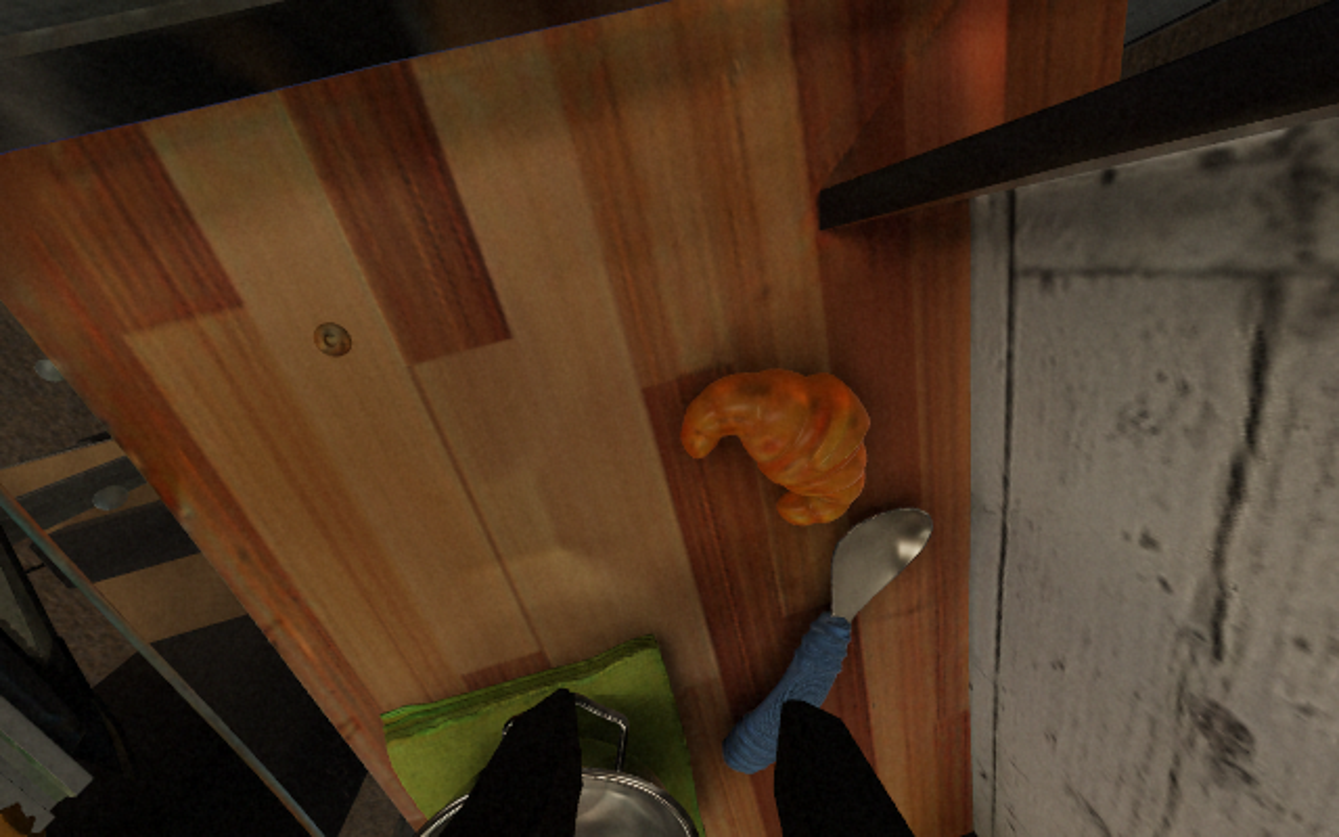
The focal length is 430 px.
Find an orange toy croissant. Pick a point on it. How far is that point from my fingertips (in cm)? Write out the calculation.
Where the fingertips would meet: pixel (675, 731), depth ≈ 8.8 cm
Orange toy croissant: pixel (768, 419), depth ≈ 11.5 cm
Ahead = object depth - fingertip depth = 11.5 - 8.8 = 2.7 cm
Right of the fingertips ≈ 2.5 cm
Down from the fingertips ≈ -6.4 cm
Straight-line distance = √(ahead² + right² + down²) = √(2.7² + 2.5² + (-6.4)²) = 7.4 cm
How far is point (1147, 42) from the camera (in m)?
0.619
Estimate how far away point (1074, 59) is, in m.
0.118
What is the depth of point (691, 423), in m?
0.124
